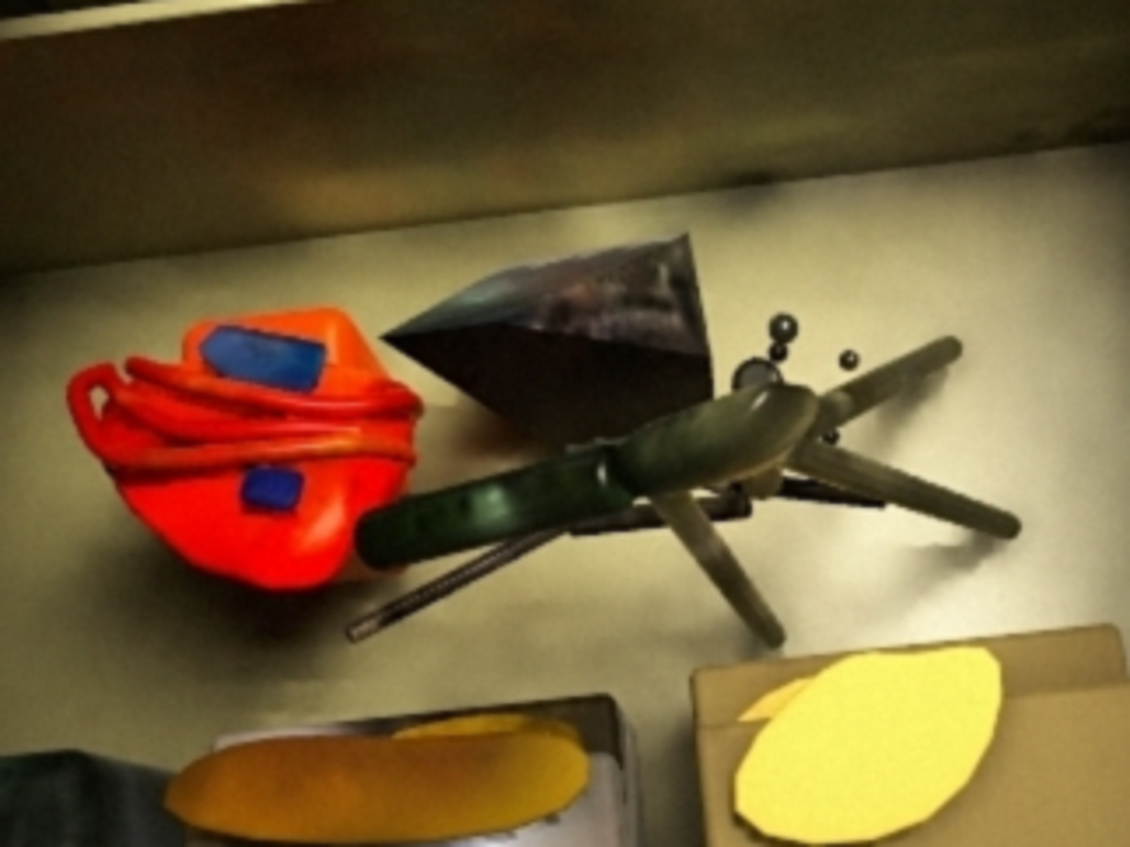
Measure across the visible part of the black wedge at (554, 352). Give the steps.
Real size ≈ 9.0 cm
Edges: (436, 374), (706, 325)
Apparent size = √((706 − 436)² + (374 − 325)²) = 274 px
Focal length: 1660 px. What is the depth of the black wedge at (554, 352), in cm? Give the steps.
Depth = focal length × real size / apparent size = 1660 × 9.0 / 274 = 54.5 cm
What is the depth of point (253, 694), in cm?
59.6
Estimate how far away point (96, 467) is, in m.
0.623
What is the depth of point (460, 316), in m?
0.484
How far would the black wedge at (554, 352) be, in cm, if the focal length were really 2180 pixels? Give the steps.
Depth = focal length × real size / apparent size = 2180 × 9.0 / 274 = 71.6 cm
